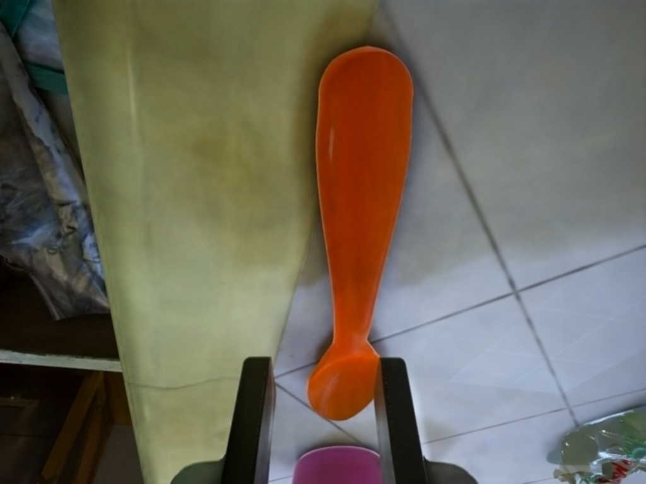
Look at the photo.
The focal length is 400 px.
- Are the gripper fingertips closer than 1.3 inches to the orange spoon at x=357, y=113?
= No.
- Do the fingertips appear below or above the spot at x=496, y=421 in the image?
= Above.
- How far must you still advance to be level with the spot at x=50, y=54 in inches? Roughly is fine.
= 9
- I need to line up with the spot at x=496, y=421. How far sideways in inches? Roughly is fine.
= 4 to the right
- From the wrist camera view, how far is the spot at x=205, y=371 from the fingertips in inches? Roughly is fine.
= 3
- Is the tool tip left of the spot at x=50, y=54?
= No.
